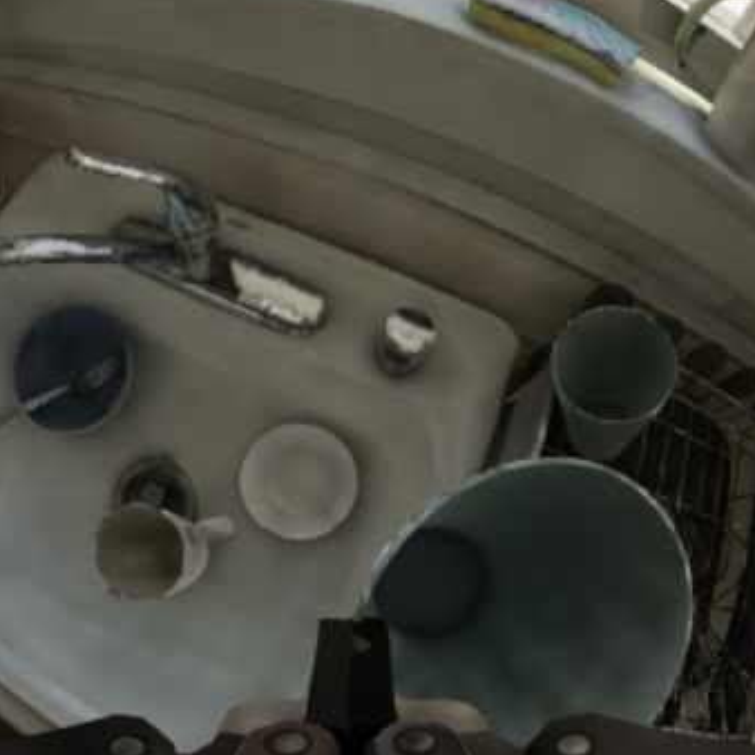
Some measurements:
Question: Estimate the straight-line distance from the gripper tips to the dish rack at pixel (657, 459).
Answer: around 446 mm

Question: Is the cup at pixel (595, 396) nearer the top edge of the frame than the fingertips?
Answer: yes

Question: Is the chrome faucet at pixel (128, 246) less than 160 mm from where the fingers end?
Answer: no

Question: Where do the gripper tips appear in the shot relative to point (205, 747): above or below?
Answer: above

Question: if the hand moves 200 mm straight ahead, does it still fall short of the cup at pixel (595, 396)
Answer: yes

